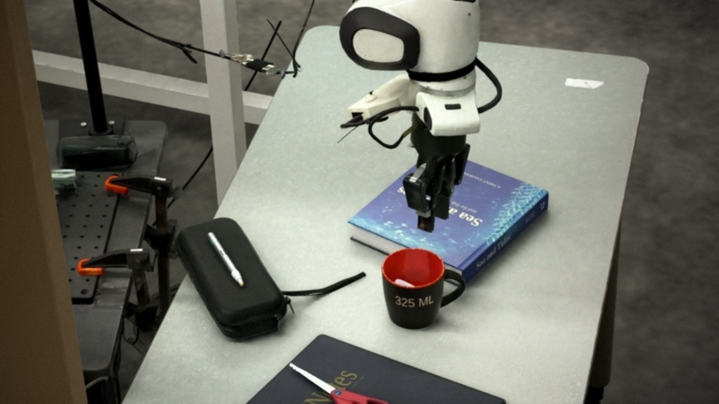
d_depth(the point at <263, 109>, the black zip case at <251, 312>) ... 1.43 m.
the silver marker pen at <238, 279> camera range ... 2.51 m.
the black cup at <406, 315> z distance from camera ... 2.49 m.
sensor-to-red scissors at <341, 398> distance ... 2.36 m.
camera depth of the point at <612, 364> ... 3.56 m.
